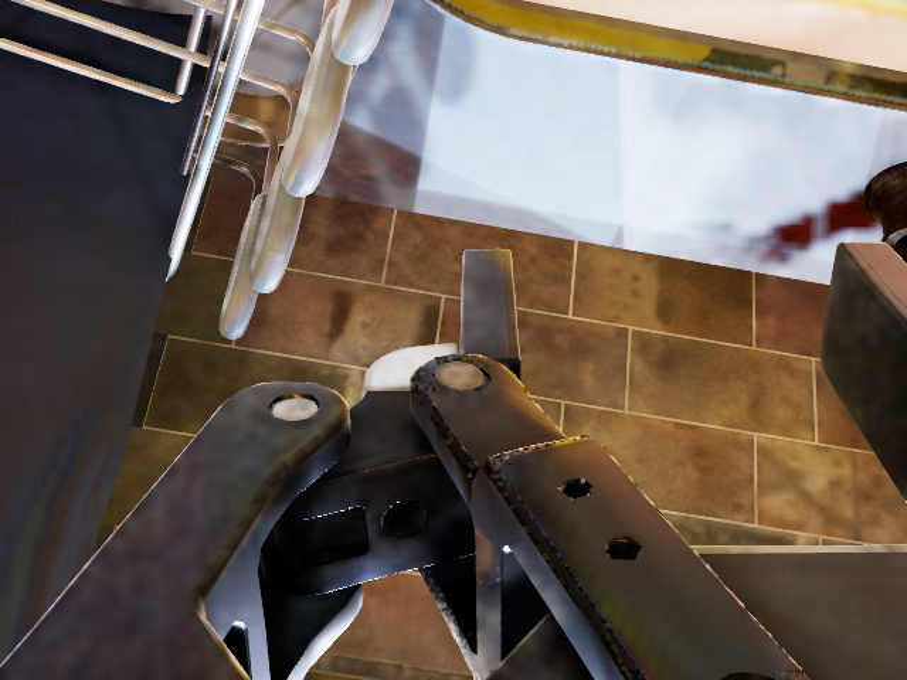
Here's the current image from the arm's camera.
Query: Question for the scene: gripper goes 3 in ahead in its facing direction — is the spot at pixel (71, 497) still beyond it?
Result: Yes
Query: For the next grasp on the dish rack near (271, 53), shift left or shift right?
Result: Left
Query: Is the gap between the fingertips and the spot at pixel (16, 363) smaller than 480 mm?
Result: Yes
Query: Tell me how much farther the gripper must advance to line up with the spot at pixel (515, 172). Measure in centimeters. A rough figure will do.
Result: Approximately 36 cm
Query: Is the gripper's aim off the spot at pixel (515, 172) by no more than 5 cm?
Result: No
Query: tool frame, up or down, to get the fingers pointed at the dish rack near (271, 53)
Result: Down
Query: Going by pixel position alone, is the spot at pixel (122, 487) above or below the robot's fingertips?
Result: Below
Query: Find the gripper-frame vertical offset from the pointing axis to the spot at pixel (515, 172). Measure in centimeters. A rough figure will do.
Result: Down by 10 cm
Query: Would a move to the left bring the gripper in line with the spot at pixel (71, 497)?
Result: Yes
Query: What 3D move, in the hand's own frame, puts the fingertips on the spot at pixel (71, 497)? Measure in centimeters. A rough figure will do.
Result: Left by 17 cm; down by 16 cm; forward by 17 cm
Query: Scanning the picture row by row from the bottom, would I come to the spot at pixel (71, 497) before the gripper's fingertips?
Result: Yes
